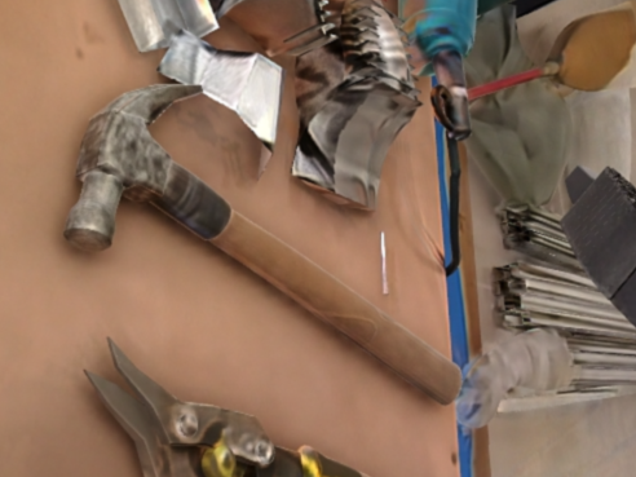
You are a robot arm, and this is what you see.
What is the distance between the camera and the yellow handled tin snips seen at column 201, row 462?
0.410 m
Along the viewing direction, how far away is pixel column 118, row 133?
0.404 m
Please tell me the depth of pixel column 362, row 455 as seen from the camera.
0.523 m
